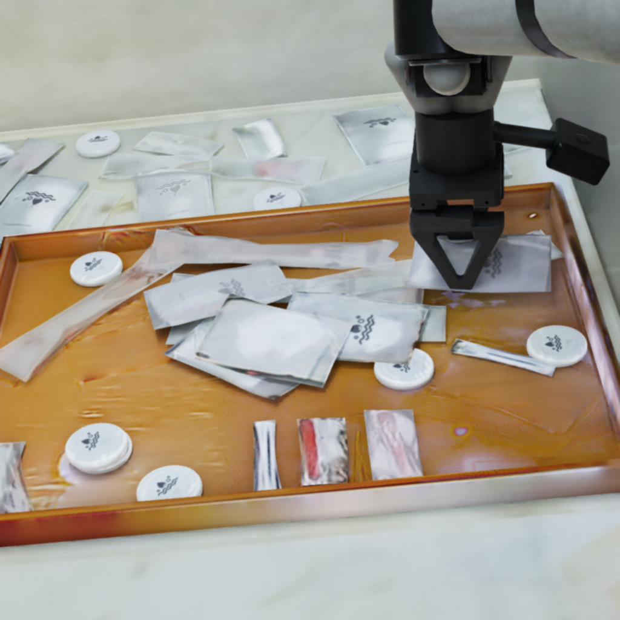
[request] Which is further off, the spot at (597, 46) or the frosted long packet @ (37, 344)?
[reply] frosted long packet @ (37, 344)
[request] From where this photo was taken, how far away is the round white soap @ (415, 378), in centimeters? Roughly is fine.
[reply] 102
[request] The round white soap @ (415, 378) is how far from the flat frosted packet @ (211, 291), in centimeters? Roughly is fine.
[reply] 19
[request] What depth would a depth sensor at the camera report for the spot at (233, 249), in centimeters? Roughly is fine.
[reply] 116
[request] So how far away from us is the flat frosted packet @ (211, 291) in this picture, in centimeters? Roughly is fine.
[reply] 112
